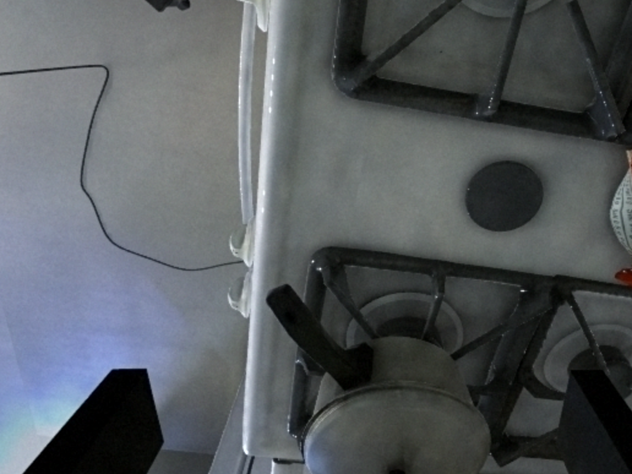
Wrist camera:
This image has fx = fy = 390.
Query: Can you tell me whether the silver lidded cookware @ [435, 451] or the point at [234, 91] is closer to the camera?
Result: The silver lidded cookware @ [435, 451] is the nearer one.
Query: What depth does the camera see the stove grate @ [323, 266] at in centimeters? No need to be exact.
Result: Close to 36 cm.
Query: Depth reading at the point at [442, 180] in centimeters? No need to be exact.
Result: Close to 31 cm.
Query: Give me the range from the camera to the point at [553, 381]. I need it in centimeters. No need to be exact.
Result: About 47 cm.
Query: Tell me how far into the scene the point at [480, 308] sits, measured from the camera. I need it in centimeters. No need to be exact.
Result: Around 42 cm.
Query: Please report the distance between the lens and the point at [134, 26]. I need it in centimeters. No need to be exact.
Result: 115 cm.
